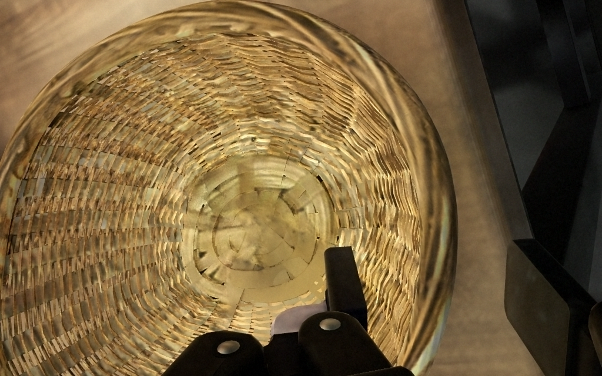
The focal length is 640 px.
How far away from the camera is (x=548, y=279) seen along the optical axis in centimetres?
13.6

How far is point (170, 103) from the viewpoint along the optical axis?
25.3 cm

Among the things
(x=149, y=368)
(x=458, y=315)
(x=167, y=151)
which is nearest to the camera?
(x=458, y=315)

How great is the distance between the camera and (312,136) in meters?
0.242

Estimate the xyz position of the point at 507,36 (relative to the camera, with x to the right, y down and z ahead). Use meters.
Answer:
(0.374, -0.276, 1.154)

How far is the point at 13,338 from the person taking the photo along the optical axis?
0.929 feet

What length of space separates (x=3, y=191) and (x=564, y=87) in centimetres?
74.9

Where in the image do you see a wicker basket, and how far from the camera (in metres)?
[264, 242], 0.274 metres

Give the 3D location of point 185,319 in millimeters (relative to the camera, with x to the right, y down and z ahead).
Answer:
(-55, 63, 301)

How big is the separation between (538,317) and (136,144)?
7.27 inches

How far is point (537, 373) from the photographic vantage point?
0.240m

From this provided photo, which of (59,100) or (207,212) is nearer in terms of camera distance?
(59,100)

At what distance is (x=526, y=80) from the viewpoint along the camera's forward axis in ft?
3.810

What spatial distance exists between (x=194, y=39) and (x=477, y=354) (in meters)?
0.160

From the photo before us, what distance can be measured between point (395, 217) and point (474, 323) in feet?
0.202

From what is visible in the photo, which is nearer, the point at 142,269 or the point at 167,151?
the point at 167,151

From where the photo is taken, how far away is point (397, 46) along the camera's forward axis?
0.747 feet

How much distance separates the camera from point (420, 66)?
0.226 m
